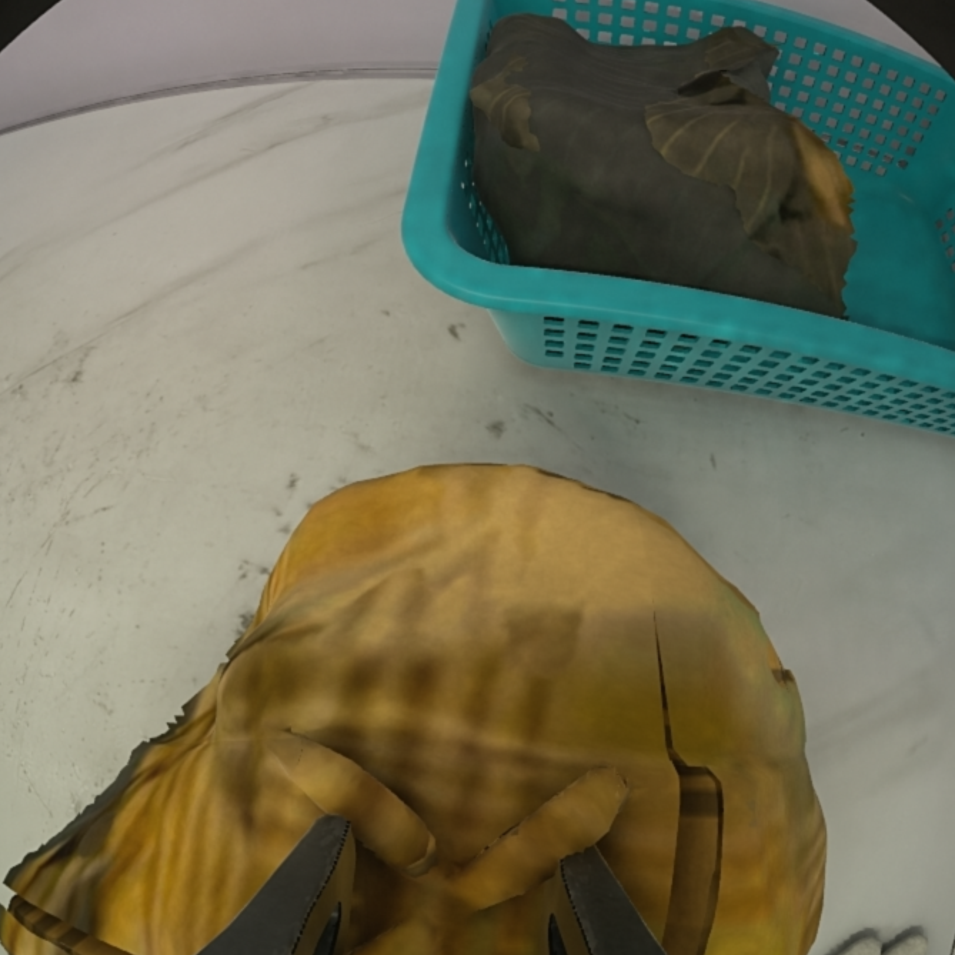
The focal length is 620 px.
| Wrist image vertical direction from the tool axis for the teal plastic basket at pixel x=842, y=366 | Up. |
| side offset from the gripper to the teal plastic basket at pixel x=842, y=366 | Right by 150mm. |
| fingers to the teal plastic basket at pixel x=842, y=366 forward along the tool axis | 158mm. |
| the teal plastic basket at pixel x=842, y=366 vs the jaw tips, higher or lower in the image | Higher. |
